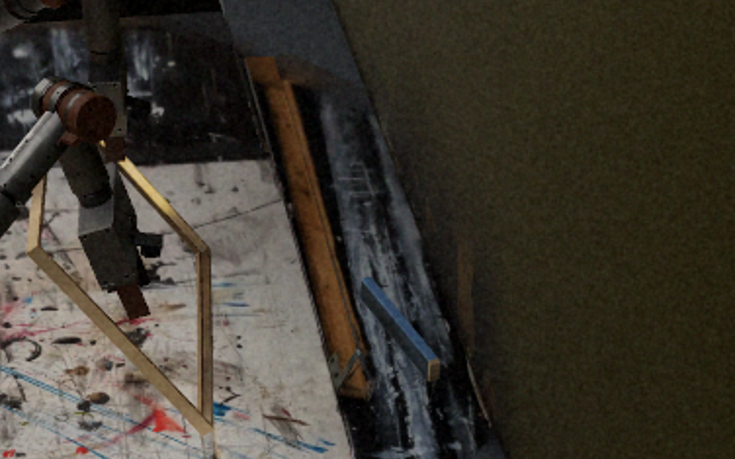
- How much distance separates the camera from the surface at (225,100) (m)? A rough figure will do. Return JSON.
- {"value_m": 3.8}
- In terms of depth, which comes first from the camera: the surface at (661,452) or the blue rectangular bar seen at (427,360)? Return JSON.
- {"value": "surface at (661,452)"}
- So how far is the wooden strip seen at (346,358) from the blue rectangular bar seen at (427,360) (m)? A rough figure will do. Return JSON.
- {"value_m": 0.1}
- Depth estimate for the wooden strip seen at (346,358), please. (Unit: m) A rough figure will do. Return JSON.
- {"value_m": 3.2}
